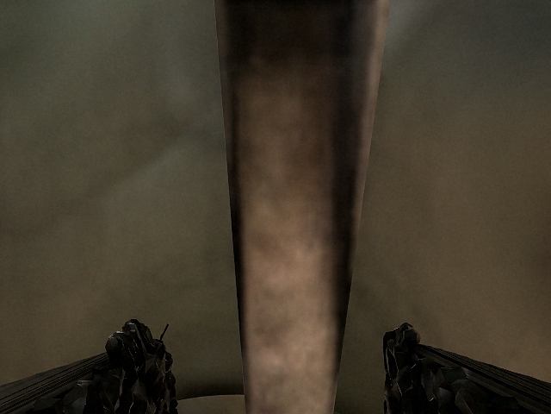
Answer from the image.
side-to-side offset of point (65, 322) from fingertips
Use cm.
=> left: 6.6 centimeters
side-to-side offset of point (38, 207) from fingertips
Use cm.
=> left: 7.2 centimeters
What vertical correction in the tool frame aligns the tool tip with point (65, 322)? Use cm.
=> down: 4.5 centimeters
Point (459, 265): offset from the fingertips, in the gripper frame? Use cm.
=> right: 5.8 centimeters, then down: 2.7 centimeters, then forward: 11.1 centimeters
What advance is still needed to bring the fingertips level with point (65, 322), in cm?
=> about 10.8 centimeters
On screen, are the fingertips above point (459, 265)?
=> no
